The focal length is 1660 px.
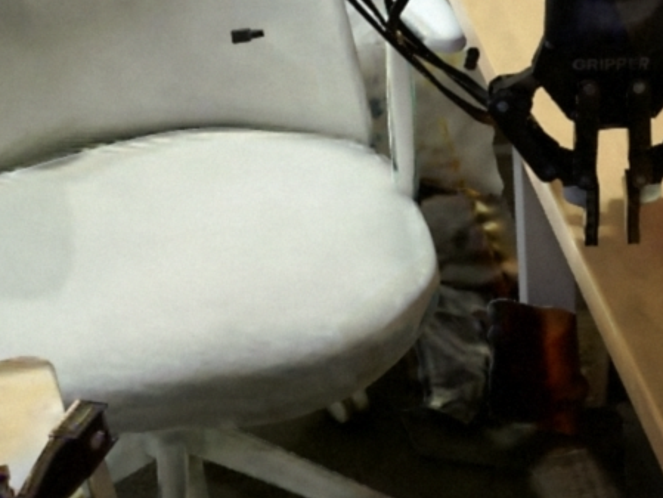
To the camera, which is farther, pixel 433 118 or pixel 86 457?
pixel 433 118

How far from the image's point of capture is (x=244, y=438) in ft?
5.909

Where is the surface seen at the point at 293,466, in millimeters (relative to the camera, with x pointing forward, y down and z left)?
(1790, 234, 41)

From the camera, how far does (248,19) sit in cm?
169.8

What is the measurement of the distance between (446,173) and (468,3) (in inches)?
45.21

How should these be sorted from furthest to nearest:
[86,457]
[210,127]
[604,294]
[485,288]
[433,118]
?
[433,118] > [485,288] > [210,127] > [604,294] > [86,457]

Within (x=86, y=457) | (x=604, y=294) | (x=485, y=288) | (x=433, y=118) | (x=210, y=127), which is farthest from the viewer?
(x=433, y=118)

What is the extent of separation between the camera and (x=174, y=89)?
1764 millimetres

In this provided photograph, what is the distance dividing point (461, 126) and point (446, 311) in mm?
331

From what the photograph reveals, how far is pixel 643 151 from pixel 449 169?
60.34 inches

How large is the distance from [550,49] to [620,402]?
1.268 m

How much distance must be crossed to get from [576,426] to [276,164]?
0.551 metres

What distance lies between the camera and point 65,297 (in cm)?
150.9

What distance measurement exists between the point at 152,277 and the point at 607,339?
679 mm

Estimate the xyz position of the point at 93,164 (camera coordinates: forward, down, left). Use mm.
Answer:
(1713, -87, 246)

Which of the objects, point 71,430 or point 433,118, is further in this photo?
point 433,118

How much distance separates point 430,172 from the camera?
95.64 inches

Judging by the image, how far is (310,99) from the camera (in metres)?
1.716

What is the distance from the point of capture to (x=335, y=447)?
2.052 metres

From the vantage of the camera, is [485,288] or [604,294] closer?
[604,294]

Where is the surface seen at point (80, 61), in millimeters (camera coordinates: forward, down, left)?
(1750, -198, 265)

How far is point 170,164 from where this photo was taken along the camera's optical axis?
5.526 feet

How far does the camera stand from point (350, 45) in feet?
5.476
